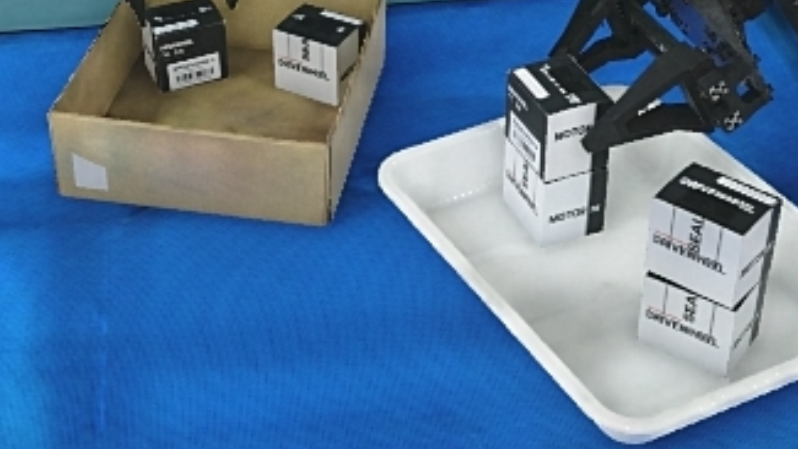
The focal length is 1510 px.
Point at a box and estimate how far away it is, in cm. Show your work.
Location: (190, 42)
Opposite edges: (176, 2), (195, 85)
Span in the image = √((195 − 176)² + (85 − 2)²) = 85 px
Real span ≈ 6.9 cm
Distance = focal length × real span ÷ span in the image = 1510 × 6.9 ÷ 85 = 122.6 cm
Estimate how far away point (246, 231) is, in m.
1.07
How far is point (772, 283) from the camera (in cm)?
98.6
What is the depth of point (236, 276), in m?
1.03
